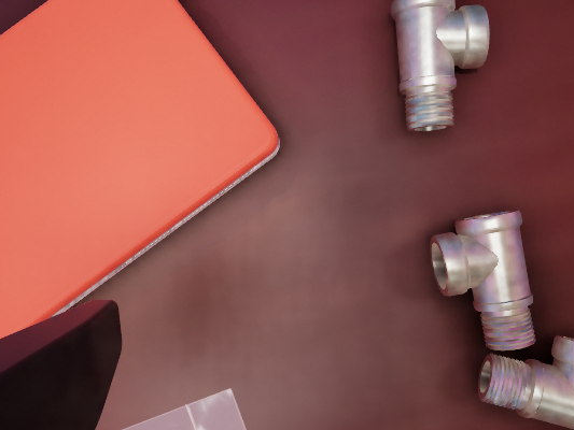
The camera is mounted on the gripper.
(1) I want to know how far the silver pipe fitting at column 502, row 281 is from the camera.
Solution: 9.1 inches.
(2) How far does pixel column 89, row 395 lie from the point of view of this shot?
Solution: 3.8 inches.
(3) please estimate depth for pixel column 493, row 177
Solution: 10.1 inches.
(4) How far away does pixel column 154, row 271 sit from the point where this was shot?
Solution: 10.2 inches.
